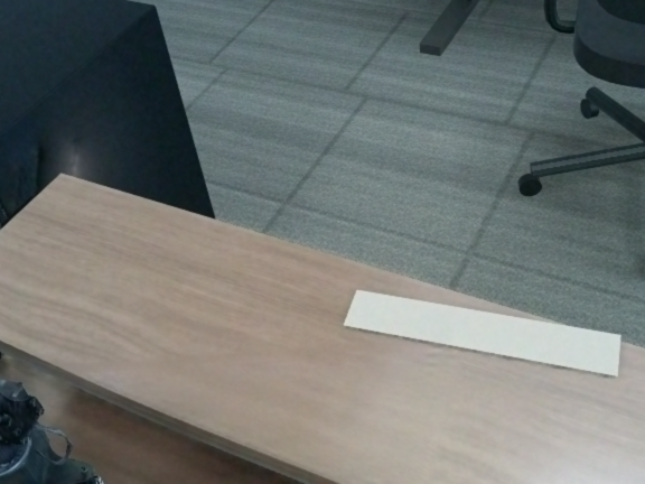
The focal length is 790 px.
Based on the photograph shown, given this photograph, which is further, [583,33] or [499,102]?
[499,102]

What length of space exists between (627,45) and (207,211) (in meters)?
0.931

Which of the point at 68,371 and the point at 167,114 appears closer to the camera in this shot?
the point at 68,371

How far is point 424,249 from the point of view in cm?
187.7

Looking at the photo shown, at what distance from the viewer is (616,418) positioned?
0.567 metres

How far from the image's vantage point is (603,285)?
1741mm

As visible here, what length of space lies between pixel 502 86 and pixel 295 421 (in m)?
1.891

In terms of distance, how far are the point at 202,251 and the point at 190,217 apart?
0.050m

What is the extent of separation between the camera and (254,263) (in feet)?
2.353

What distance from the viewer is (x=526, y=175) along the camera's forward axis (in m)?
1.941

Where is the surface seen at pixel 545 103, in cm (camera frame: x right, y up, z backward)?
(63.3, 39.2, -222.6)

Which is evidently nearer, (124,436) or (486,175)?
(124,436)

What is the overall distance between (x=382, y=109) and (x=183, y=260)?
5.385ft

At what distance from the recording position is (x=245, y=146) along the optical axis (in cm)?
223.8

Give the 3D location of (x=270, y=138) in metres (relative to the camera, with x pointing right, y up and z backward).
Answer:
(-0.149, 0.297, -2.252)

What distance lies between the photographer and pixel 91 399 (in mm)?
787

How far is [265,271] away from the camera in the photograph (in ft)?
2.325

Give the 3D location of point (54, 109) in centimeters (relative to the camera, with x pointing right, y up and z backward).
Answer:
(-42.7, 21.2, -125.5)

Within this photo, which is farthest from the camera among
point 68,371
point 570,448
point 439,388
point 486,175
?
point 486,175

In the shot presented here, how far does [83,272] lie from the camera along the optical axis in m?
0.733

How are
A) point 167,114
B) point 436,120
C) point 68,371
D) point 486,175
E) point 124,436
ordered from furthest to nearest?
point 436,120
point 486,175
point 167,114
point 124,436
point 68,371

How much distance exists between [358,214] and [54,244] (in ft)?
4.181

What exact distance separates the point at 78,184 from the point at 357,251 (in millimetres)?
1125
